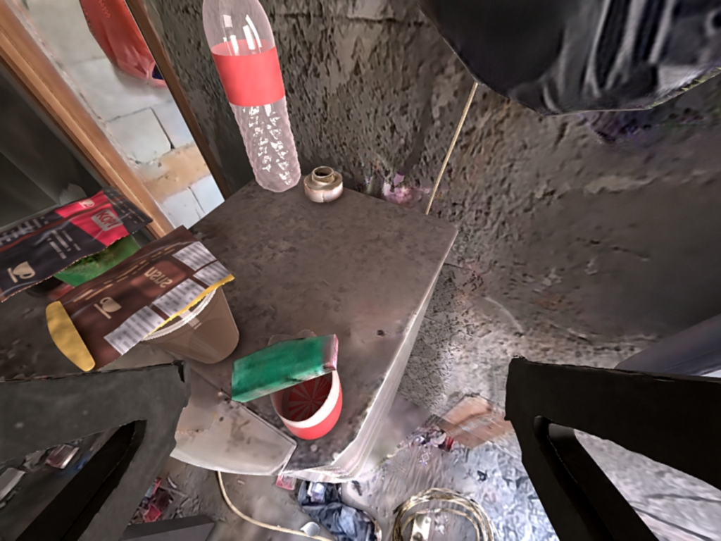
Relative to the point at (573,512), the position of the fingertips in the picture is higher.
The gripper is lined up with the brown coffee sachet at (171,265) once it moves 4.9 in to the left and 0.6 in up.
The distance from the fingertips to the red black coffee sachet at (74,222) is 11.2 in.
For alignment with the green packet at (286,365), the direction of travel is left.
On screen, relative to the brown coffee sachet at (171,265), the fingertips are lower.
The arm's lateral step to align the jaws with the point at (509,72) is 4.5 in to the right.
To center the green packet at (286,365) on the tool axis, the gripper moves 1.3 in to the left and 1.1 in down.
